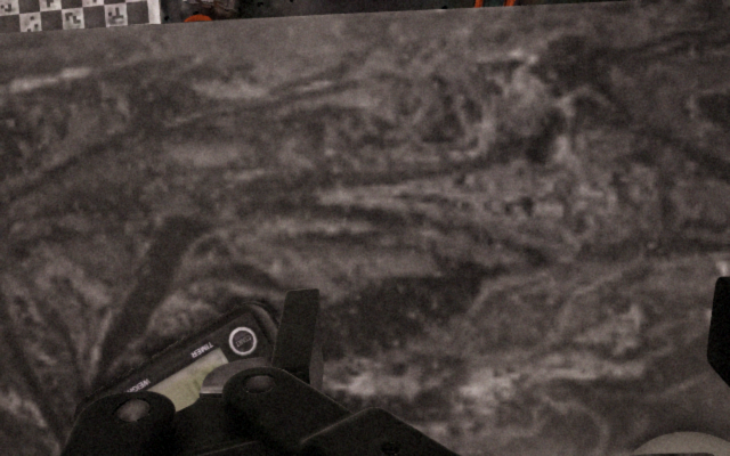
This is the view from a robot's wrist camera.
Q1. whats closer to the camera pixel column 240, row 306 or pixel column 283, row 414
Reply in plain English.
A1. Pixel column 283, row 414 is nearer the lens.

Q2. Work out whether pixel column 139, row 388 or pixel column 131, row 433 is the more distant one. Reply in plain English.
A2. The farther one is pixel column 139, row 388.

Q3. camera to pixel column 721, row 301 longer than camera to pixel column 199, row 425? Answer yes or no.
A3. yes

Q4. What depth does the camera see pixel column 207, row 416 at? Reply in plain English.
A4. It's 11.0 centimetres away.

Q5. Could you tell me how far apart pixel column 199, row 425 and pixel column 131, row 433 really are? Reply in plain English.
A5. Best guess: 1.3 centimetres.

